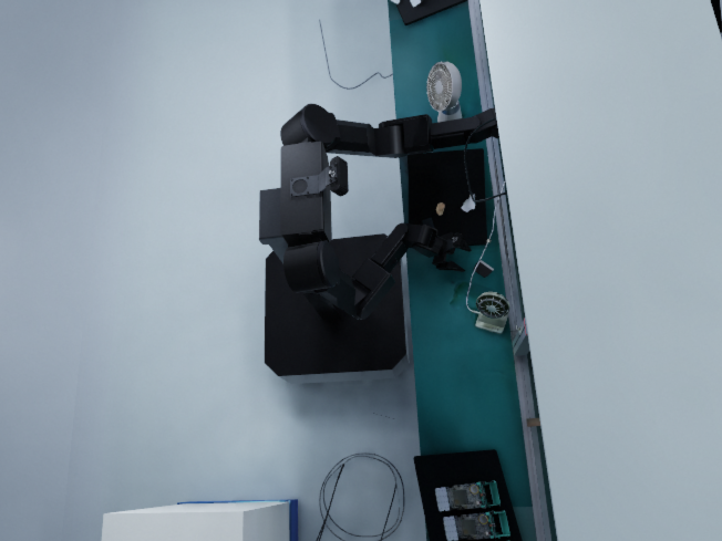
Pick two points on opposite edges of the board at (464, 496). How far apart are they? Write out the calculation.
Actual size: about 17.7 cm
Edges: (436, 501), (498, 492)
Size in pixels = sqrt((498 - 436)^2 + (501 - 492)^2) = 63 px
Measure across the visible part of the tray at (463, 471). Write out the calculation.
Actual size: about 24.9 cm
Edges: (426, 525), (512, 508)
Size in pixels = sqrt((512 - 426)^2 + (525 - 508)^2) = 88 px
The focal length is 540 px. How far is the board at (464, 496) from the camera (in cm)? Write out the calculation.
Distance = focal length * actual size / size in pixels = 540 * 17.7 / 63 = 151.7 cm
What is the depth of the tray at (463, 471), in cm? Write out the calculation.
Distance = focal length * actual size / size in pixels = 540 * 24.9 / 88 = 152.8 cm
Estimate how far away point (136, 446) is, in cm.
259.7
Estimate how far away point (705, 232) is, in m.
1.14
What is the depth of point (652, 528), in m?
1.01
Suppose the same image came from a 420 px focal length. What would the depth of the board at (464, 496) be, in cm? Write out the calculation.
Distance = focal length * actual size / size in pixels = 420 * 17.7 / 63 = 118.0 cm
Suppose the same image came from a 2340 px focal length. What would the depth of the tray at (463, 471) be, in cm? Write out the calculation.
Distance = focal length * actual size / size in pixels = 2340 * 24.9 / 88 = 662.1 cm
